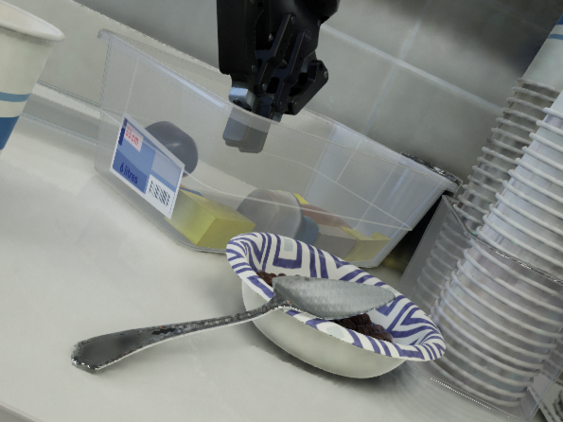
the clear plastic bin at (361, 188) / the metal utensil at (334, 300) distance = 20.1 centimeters
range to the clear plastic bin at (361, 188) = 57.6 centimeters
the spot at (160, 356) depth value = 33.0 centimeters
